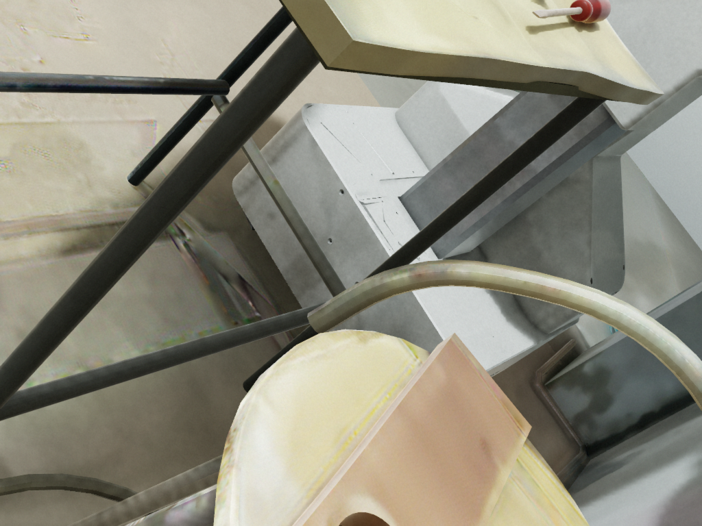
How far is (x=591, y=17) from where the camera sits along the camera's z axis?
0.785 m

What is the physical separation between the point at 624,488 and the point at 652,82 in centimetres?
80.7

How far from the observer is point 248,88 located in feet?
1.585

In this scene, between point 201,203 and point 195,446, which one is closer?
point 195,446

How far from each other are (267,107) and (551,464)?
1.383 metres

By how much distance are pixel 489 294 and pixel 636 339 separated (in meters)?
0.831

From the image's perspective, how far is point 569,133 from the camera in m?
1.177

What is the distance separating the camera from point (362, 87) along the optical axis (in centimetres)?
212.1

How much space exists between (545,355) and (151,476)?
115.2cm

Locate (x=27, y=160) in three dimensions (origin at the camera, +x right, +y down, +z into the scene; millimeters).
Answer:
(-463, -147, 1198)

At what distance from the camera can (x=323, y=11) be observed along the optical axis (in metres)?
0.405

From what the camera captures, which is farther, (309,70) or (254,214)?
(254,214)

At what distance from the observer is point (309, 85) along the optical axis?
75.85 inches

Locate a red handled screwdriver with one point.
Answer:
[594, 9]

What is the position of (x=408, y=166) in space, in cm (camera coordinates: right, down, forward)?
(9.9, -16.6, 143.5)

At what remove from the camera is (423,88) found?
4.843ft

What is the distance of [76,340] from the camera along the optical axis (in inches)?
42.49

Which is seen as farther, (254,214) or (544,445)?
(544,445)
